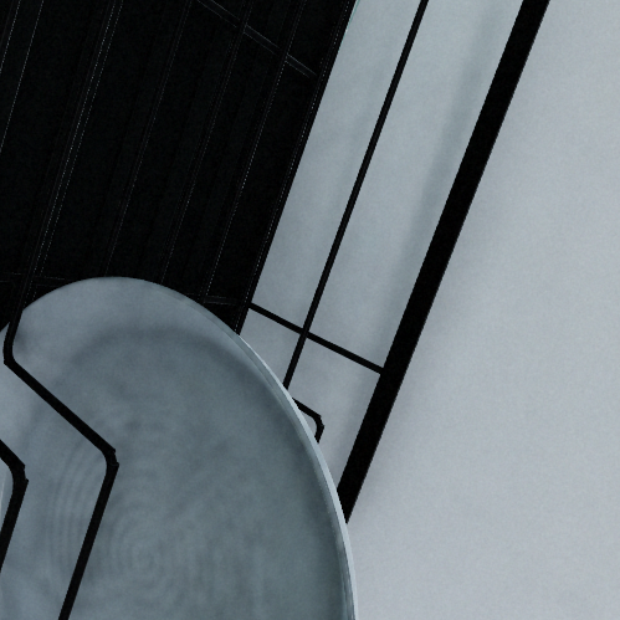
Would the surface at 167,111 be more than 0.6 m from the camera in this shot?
No
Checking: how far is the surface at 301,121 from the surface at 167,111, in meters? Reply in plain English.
The vector from the surface at 301,121 to the surface at 167,111 has a length of 0.067 m.
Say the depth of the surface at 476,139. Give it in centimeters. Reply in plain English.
Along the camera's viewing axis, the surface at 476,139 is 25.7 cm out.
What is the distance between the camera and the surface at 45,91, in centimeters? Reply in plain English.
Looking through the camera, the surface at 45,91 is about 22.0 cm away.
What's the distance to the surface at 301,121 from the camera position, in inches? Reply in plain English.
From where the picture was taken, the surface at 301,121 is about 11.6 in away.
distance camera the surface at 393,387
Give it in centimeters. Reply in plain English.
The distance from the camera to the surface at 393,387 is 27.2 cm.
